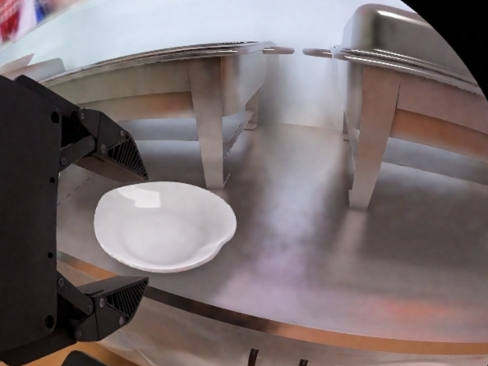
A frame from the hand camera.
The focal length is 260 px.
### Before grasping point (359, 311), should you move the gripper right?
Yes.

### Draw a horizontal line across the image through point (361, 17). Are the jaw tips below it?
Yes.

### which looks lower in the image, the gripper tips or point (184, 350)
Point (184, 350).

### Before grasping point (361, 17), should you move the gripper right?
Yes.

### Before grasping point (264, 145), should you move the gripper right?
Yes.

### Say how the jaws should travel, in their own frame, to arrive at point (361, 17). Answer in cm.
Right by 21.5 centimeters, up by 23.1 centimeters, forward by 1.0 centimeters.

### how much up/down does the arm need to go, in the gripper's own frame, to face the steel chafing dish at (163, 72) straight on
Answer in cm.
Up by 20.3 centimeters.

